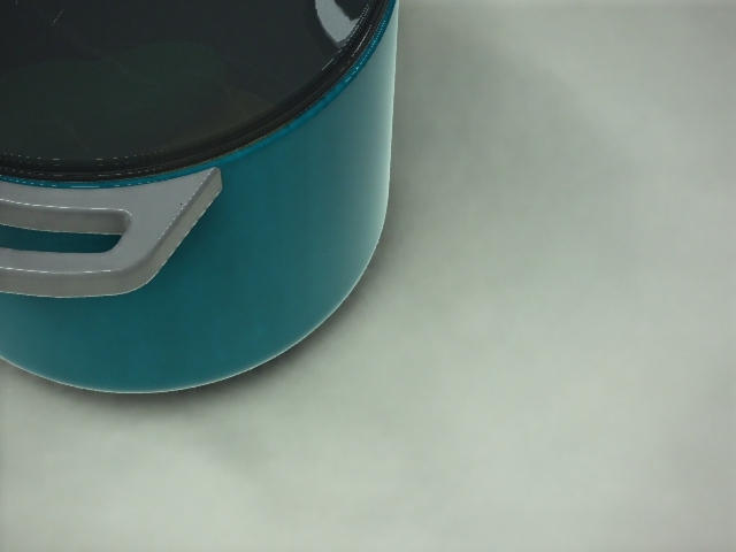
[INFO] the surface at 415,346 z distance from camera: 364mm.
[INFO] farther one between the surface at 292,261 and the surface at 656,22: The surface at 656,22.
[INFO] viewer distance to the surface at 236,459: 348mm.
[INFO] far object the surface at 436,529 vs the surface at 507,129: The surface at 507,129.
